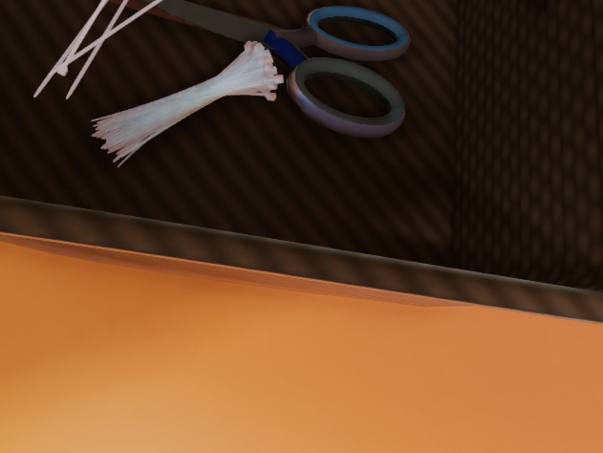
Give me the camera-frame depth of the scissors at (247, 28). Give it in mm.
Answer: 338 millimeters.
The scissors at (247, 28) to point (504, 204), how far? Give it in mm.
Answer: 171 millimeters.
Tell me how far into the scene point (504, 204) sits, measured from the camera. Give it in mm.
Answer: 311 millimeters.
